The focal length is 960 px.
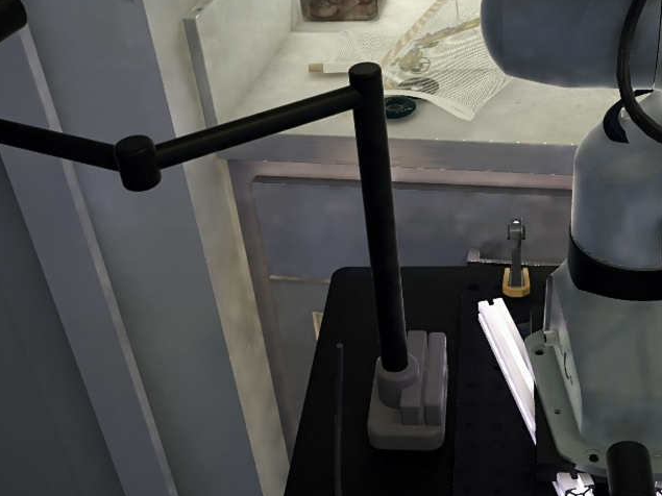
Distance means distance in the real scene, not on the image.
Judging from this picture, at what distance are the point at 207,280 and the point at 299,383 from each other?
28.5 cm

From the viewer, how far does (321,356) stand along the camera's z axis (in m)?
1.003

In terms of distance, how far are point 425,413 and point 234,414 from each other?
0.622 meters

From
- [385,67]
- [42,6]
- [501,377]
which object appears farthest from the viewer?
[385,67]

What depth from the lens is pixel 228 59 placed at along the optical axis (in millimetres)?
1251

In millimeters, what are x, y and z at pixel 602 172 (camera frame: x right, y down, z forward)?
(210, -59, 744)

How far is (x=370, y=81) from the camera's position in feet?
2.336

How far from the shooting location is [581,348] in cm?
79.6

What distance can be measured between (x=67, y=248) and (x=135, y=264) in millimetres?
91

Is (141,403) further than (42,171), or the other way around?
(141,403)

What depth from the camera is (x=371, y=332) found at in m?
1.025

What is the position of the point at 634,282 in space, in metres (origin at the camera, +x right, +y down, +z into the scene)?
(0.245, 0.028, 0.775)

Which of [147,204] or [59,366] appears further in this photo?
[59,366]

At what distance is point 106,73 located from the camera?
3.707 ft

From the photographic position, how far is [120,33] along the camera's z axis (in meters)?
1.093

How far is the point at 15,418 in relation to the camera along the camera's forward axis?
1607 millimetres

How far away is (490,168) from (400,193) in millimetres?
127
